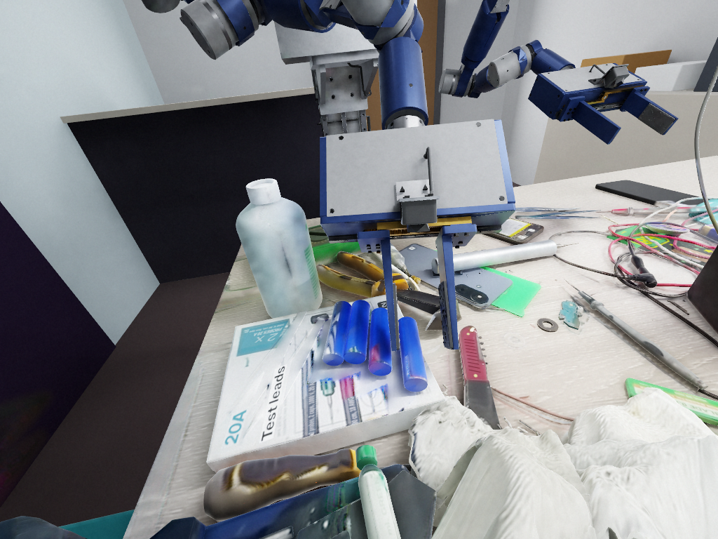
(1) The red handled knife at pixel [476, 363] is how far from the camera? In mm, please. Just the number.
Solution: 251
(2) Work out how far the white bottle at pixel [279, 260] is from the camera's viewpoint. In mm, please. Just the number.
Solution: 289
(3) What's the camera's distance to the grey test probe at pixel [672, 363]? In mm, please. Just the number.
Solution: 240
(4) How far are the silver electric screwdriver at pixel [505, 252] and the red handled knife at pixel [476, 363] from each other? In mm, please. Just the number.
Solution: 190
